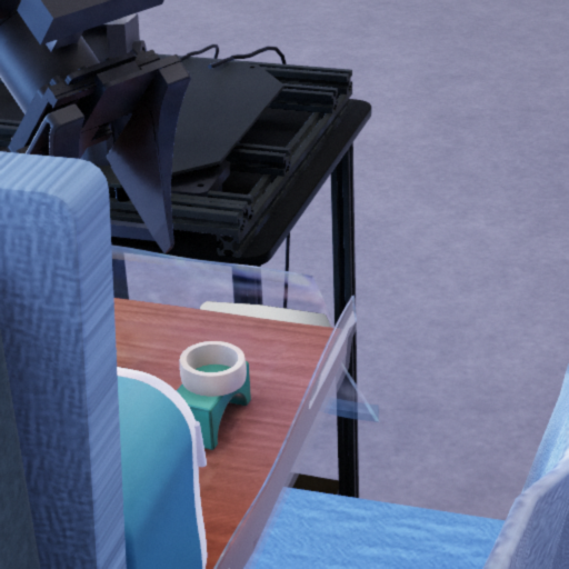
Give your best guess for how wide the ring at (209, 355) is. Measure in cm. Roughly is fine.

4 cm

